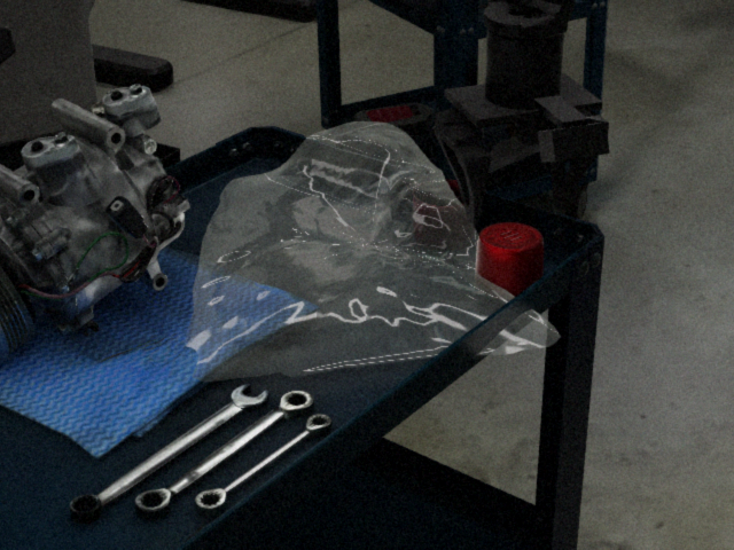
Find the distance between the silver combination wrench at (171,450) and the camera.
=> ~90 centimetres
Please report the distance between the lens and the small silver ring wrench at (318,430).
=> ~92 centimetres
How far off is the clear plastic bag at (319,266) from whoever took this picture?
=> ~109 centimetres
